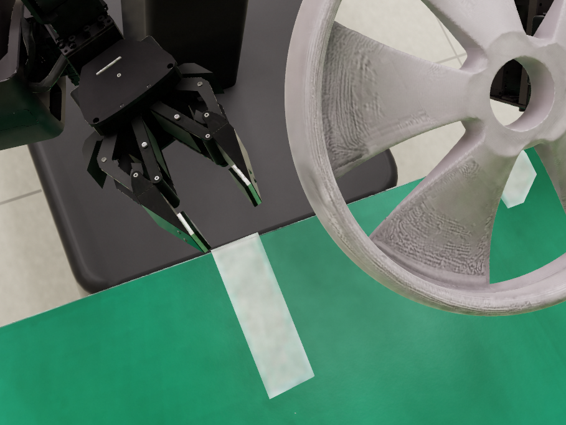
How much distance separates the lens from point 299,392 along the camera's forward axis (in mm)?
838

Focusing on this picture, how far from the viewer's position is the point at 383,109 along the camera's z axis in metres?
0.566

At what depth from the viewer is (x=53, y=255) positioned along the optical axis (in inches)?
66.72

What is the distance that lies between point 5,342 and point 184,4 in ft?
2.017

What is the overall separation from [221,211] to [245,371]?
26.26 inches

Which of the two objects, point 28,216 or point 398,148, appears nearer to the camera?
point 28,216

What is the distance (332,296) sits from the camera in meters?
0.874

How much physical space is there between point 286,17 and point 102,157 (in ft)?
3.479

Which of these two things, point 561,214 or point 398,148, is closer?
point 561,214

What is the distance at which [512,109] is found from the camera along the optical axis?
6.312ft

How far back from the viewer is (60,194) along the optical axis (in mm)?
1462

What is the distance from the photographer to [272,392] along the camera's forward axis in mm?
835

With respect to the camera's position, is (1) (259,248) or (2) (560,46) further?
(1) (259,248)

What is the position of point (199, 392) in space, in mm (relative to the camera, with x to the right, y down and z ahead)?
(-76, 164, 827)

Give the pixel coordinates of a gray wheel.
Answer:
(340, 122)

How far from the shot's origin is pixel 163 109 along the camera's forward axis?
62.6cm

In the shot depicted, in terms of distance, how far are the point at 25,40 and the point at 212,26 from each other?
70.9 cm

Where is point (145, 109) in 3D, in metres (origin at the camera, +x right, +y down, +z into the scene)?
(-0.095, -0.071, 0.629)
